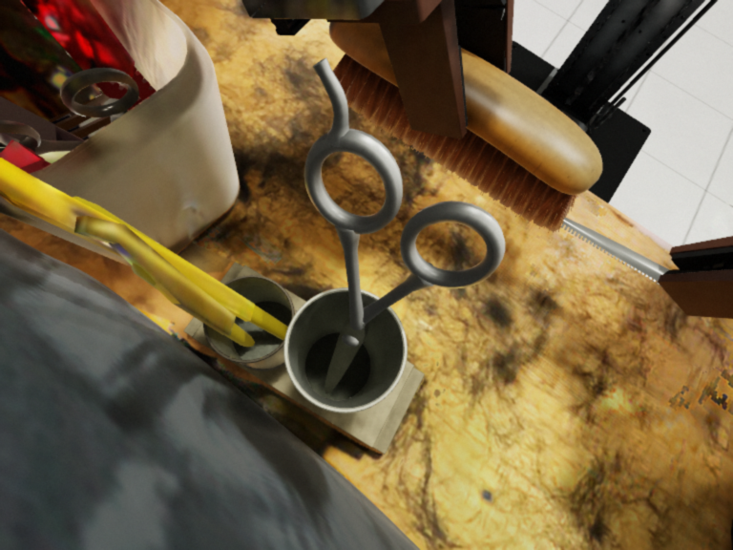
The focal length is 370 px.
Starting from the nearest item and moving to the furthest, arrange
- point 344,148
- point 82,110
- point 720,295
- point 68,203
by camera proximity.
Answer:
point 344,148
point 68,203
point 82,110
point 720,295

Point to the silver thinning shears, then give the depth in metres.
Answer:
(616, 246), 0.188 metres

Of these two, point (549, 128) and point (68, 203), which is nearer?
point (68, 203)

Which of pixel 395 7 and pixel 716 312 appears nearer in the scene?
pixel 395 7

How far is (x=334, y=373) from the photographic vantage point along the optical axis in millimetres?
170

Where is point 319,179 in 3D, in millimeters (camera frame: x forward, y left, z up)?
(85, 11, 22)

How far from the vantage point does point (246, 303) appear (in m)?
0.166

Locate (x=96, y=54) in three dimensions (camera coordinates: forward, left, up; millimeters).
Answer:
(181, 130, 106)

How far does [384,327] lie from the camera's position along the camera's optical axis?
141 mm

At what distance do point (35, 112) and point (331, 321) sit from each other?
0.553ft

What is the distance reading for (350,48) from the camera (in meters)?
0.176

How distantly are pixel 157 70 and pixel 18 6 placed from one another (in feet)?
0.190

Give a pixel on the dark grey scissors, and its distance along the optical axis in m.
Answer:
(67,88), 0.108 m

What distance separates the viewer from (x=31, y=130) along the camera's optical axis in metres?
0.120

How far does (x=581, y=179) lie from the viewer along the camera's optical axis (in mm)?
163

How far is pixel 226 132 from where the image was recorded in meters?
0.189

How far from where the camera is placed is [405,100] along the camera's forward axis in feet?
0.533

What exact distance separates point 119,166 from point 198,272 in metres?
0.049
